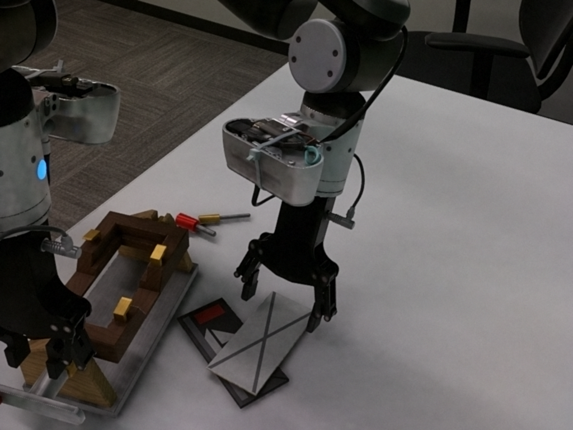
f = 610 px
closest between the lock pin seen at (182, 221) and the crank seen at (60, 410): the crank
how much farther the hinge pin seen at (206, 219) is than the thin rectangular sheet seen at (282, 324): 11.7 centimetres
the surface at (259, 283) depth from viewpoint: 68.3 centimetres
nearest pick (the black rectangular panel seen at (214, 333), the surface at (420, 111)): the black rectangular panel seen at (214, 333)
Distance (the lock pin seen at (182, 221), the thin rectangular sheet seen at (282, 324)): 19.2 centimetres
